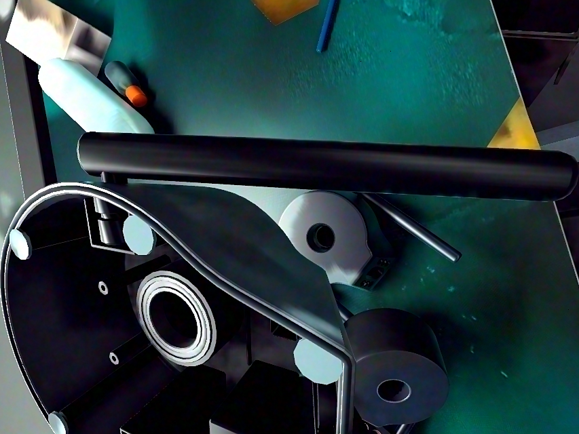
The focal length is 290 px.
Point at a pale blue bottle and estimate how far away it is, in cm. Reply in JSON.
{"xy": [90, 115], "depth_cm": 45.1}
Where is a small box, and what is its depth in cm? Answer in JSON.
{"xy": [55, 25], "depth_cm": 51.0}
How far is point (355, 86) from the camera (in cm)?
38.2
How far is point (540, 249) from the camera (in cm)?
31.2
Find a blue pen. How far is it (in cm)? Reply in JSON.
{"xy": [329, 11], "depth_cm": 38.5}
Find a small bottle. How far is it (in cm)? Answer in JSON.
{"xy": [119, 79], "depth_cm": 48.7}
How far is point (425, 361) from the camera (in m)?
0.276
